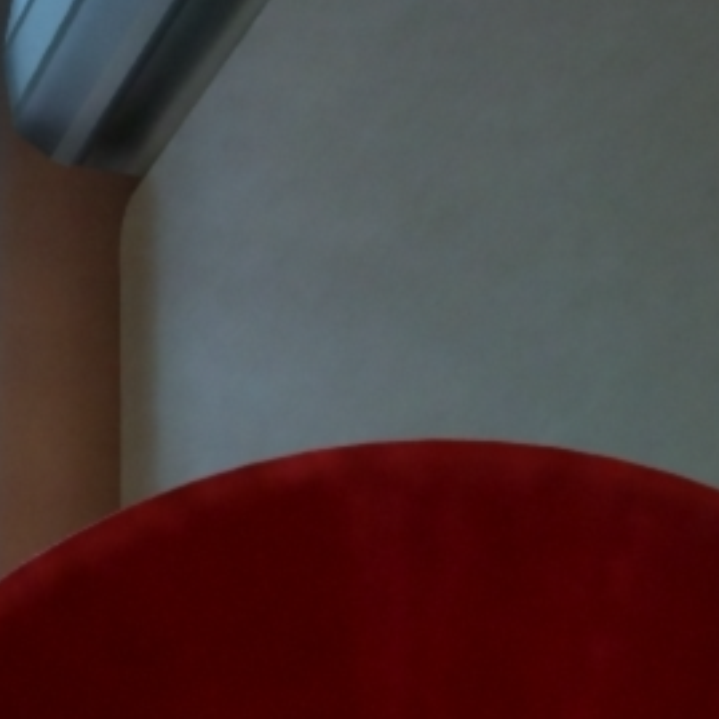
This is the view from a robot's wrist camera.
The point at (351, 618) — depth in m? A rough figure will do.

0.12

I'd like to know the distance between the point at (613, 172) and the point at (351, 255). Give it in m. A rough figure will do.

0.17

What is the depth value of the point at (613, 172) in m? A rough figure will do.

0.52

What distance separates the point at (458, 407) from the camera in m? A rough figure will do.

0.59

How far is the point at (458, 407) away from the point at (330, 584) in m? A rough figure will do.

0.47

